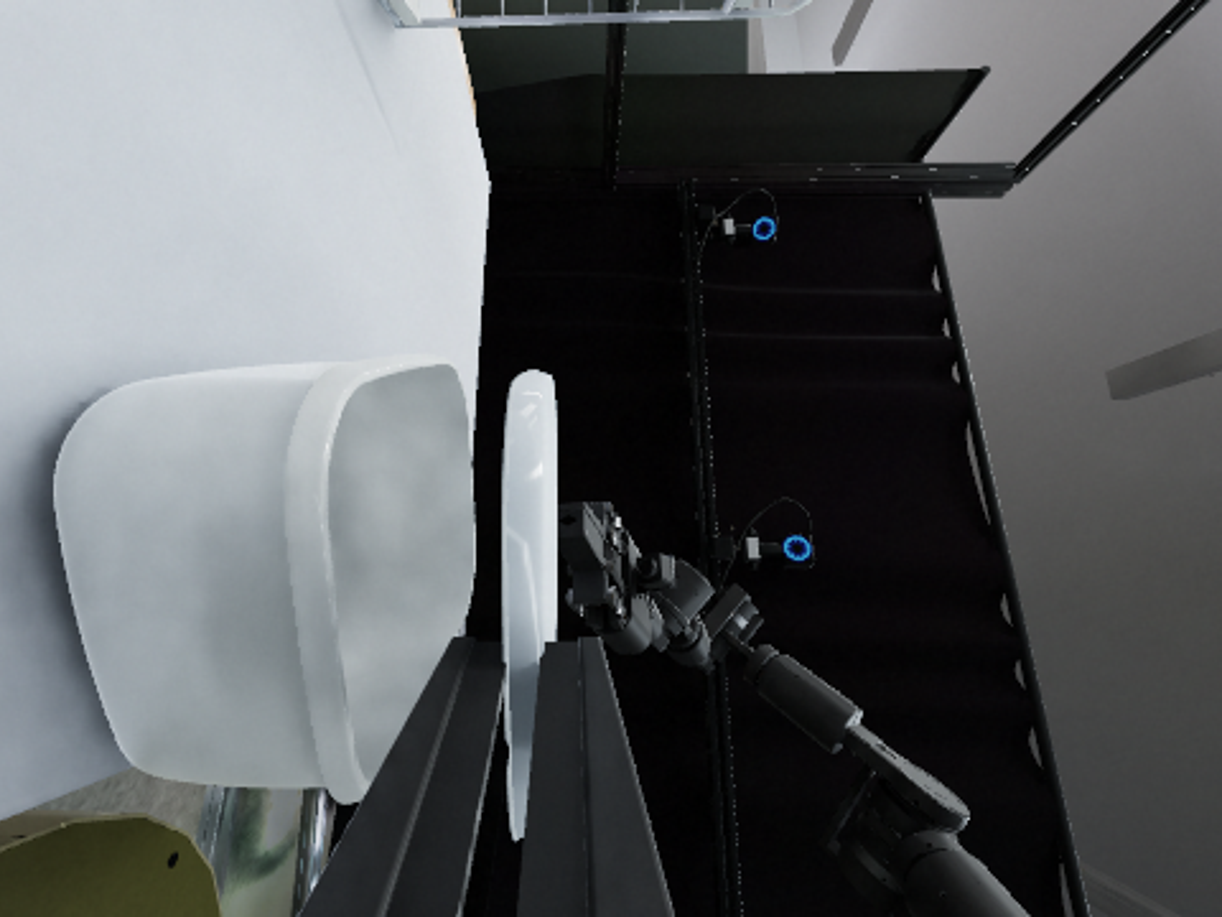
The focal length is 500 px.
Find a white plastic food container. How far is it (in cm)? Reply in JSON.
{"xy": [235, 655], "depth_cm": 10.4}
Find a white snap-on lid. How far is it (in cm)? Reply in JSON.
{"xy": [525, 541], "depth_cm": 9.2}
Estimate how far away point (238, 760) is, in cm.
11.2
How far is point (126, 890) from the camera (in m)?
0.418
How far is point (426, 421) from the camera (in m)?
0.213
